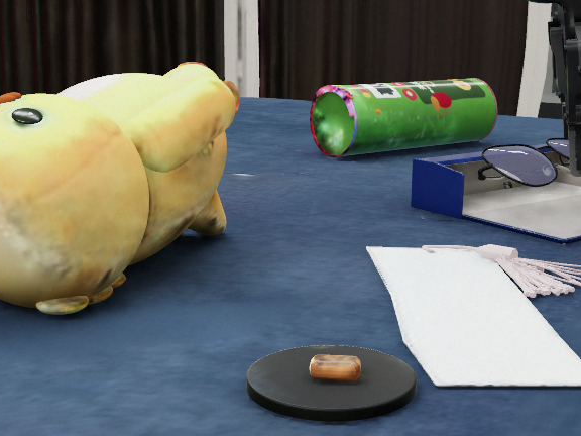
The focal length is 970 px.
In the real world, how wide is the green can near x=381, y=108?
66 mm
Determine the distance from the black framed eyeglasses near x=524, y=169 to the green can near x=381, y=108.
272 mm
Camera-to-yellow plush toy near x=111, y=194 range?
442 mm
